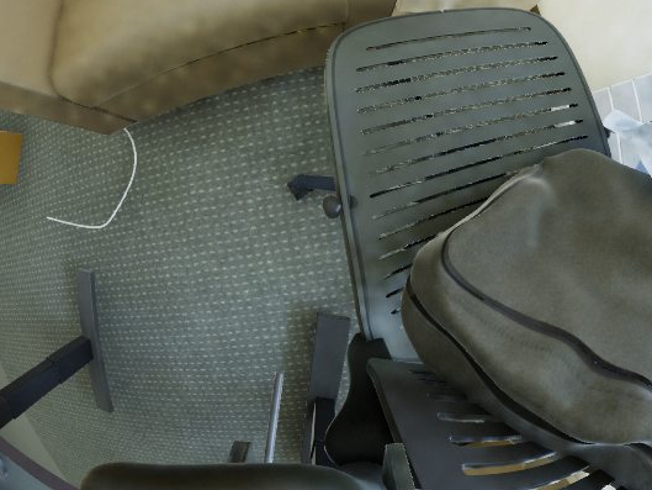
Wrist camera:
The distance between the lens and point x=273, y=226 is 840 mm.
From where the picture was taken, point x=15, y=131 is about 777 mm away.
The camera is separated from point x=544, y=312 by 217 mm.
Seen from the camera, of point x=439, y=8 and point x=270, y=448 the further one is point x=439, y=8.
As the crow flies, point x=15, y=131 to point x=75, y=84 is 912 mm.
